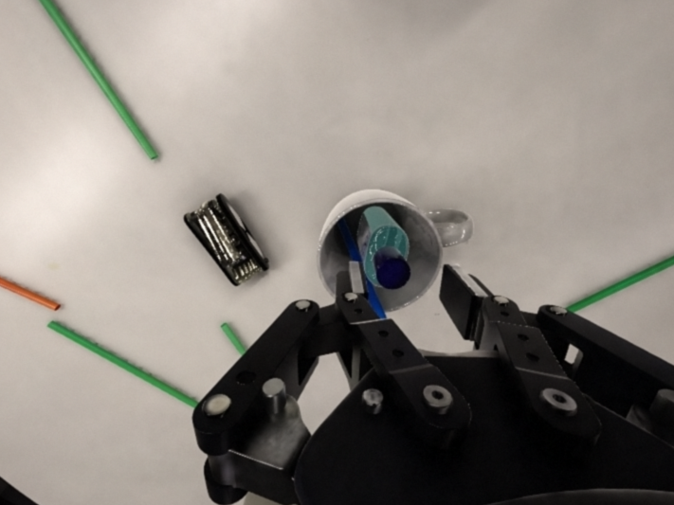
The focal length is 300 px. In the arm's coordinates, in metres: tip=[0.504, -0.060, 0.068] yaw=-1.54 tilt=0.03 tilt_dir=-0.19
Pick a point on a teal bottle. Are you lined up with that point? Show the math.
Teal bottle: pixel (385, 228)
Going straight down, the gripper lands at: (388, 259)
Offset right in the picture ≈ 0.001 m
Offset up in the picture ≈ 0.013 m
Picture right, in the arm's axes = (cos(yaw), sin(yaw)) = (cos(-1.54), sin(-1.54)) = (0.031, -1.000)
Picture up, in the arm's axes = (-sin(yaw), cos(yaw)) = (1.000, 0.031)
Move = offset right × picture right + offset up × picture up = 0.001 × (0.031, -1.000) + 0.013 × (1.000, 0.031) = (0.013, -0.001) m
New position = tip + move = (0.504, -0.060) + (0.013, -0.001) = (0.517, -0.061) m
Distance to move = √(0.013² + (-0.001)²) = 0.013 m
Lined up (within 0.02 m)? 0.013 < 0.02, so yes
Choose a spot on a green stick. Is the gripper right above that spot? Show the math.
Green stick: pixel (641, 277)
Going straight down, the gripper lands at: (388, 259)
Offset right in the picture ≈ 0.294 m
Offset up in the picture ≈ -0.060 m
Picture right, in the arm's axes = (cos(yaw), sin(yaw)) = (cos(-1.54), sin(-1.54)) = (0.031, -1.000)
Picture up, in the arm's axes = (-sin(yaw), cos(yaw)) = (1.000, 0.031)
Move = offset right × picture right + offset up × picture up = 0.294 × (0.031, -1.000) + (-0.060) × (1.000, 0.031) = (-0.051, -0.296) m
New position = tip + move = (0.504, -0.060) + (-0.051, -0.296) = (0.453, -0.356) m
Distance to move = √((-0.051)² + (-0.296)²) = 0.300 m
Lined up (within 0.02 m)? 0.300 ≥ 0.02, so no
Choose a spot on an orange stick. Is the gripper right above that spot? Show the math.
Orange stick: pixel (36, 298)
Going straight down, the gripper lands at: (388, 259)
Offset right in the picture ≈ -0.366 m
Offset up in the picture ≈ -0.094 m
Picture right, in the arm's axes = (cos(yaw), sin(yaw)) = (cos(-1.54), sin(-1.54)) = (0.031, -1.000)
Picture up, in the arm's axes = (-sin(yaw), cos(yaw)) = (1.000, 0.031)
Move = offset right × picture right + offset up × picture up = -0.366 × (0.031, -1.000) + (-0.094) × (1.000, 0.031) = (-0.105, 0.363) m
New position = tip + move = (0.504, -0.060) + (-0.105, 0.363) = (0.399, 0.303) m
Distance to move = √((-0.105)² + 0.363²) = 0.378 m
Lined up (within 0.02 m)? 0.378 ≥ 0.02, so no
